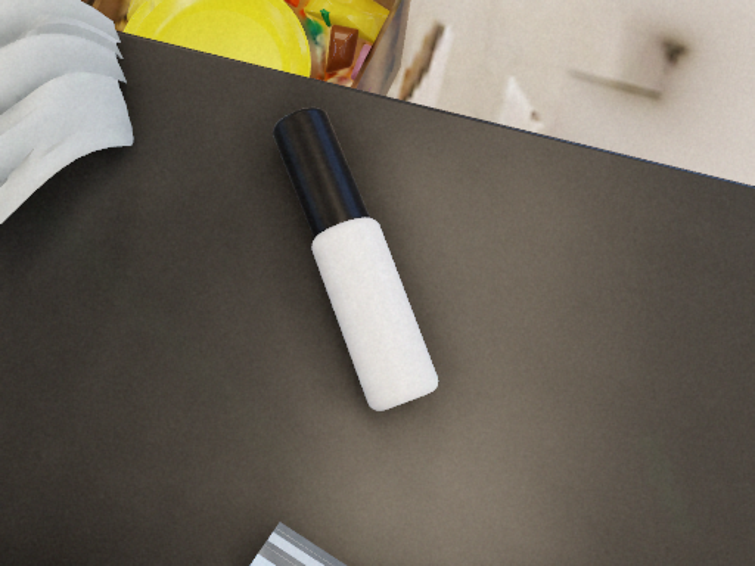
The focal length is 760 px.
the marker measured width: 1.7 cm.
the marker z distance from camera: 18.4 cm.
